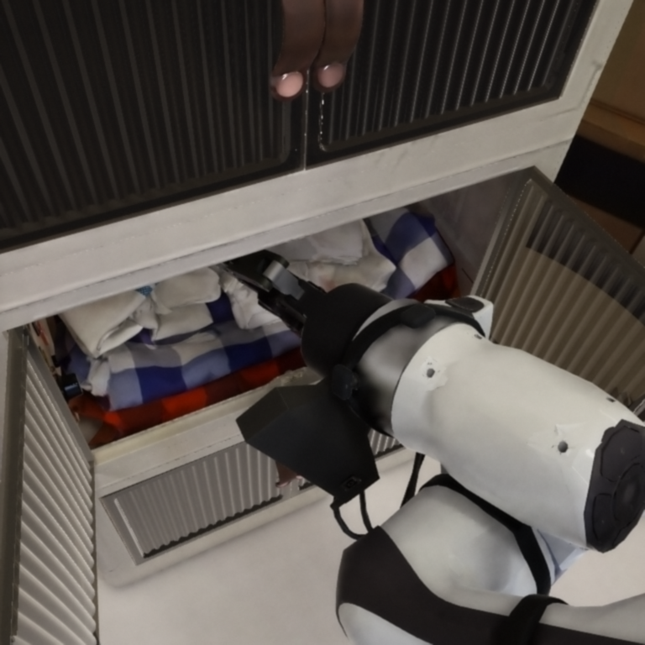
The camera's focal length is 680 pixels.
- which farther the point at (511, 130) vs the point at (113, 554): the point at (113, 554)
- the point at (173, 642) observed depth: 78.1cm
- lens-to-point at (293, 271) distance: 70.2cm
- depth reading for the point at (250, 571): 83.2cm
